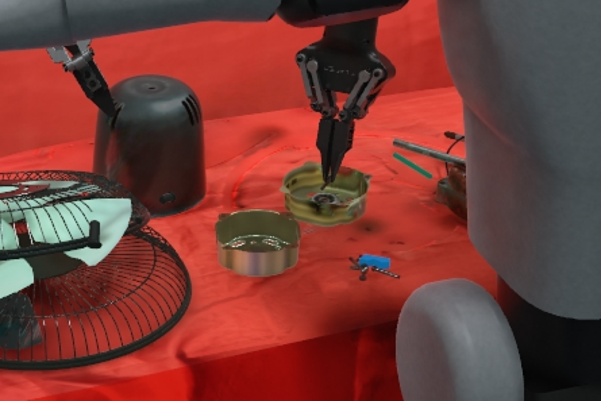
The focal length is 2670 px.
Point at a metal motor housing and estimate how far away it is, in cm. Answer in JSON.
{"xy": [264, 228], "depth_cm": 248.9}
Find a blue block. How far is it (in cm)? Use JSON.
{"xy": [366, 259], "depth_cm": 244.2}
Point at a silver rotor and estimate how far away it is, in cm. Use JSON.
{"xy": [396, 142], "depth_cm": 254.1}
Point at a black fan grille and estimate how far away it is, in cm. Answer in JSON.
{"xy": [66, 263], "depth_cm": 236.5}
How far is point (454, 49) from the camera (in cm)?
192.1
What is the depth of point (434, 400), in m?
2.03
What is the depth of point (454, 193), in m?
2.51
